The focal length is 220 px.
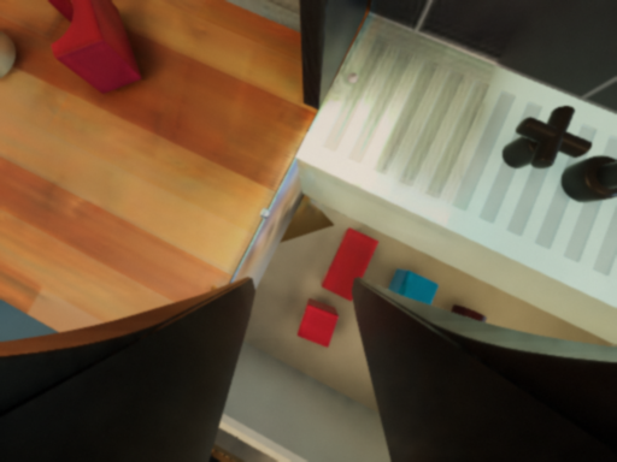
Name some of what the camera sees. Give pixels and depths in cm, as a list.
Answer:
- red arch block (94, 53): 12.9 cm
- red rectangular block (340, 268): 19.8 cm
- red cube (324, 324): 19.2 cm

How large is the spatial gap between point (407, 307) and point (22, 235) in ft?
0.757

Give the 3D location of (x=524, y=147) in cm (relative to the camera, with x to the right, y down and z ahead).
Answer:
(12.3, -4.8, 12.6)

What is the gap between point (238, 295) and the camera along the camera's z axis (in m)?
0.086

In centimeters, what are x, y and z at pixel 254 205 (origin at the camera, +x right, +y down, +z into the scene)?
(-3.5, -1.7, 14.2)

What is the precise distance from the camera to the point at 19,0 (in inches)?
6.40

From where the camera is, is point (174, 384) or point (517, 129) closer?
point (174, 384)

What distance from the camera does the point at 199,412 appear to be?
60 millimetres

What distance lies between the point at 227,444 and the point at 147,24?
89.5 centimetres

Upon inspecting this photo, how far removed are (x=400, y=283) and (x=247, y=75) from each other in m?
0.205

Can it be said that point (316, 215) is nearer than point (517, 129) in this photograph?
No

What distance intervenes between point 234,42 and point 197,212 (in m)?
0.122

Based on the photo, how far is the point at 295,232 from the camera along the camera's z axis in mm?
232

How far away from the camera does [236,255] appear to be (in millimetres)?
139

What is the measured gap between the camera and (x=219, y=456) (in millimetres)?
465

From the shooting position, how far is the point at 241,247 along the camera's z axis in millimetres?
140

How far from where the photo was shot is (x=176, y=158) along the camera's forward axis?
0.147 m

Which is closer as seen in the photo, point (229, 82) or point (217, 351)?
point (217, 351)
